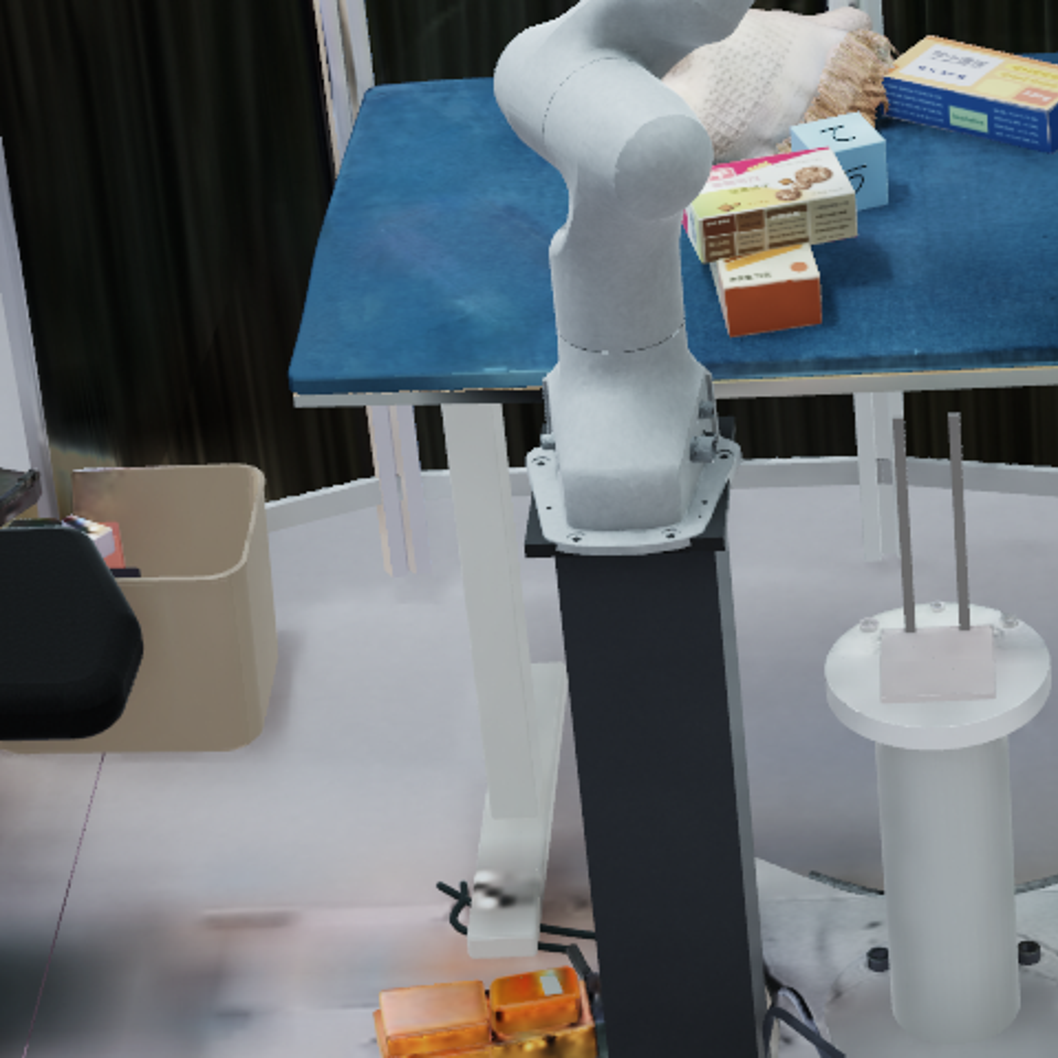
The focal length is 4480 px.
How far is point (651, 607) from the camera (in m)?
3.915
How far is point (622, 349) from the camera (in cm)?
379.6
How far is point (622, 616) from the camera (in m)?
3.921
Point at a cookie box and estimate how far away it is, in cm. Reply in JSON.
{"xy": [796, 195], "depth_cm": 412.8}
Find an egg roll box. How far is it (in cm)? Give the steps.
Location: (765, 289)
Endpoints: (719, 300), (819, 282)
Size in pixels = sqrt((819 - 719)^2 + (300 - 282)^2) = 102 px
True size ≈ 9.4 cm
Depth = focal length * true size / size in pixels = 4480 * 9.4 / 102 = 412.9 cm
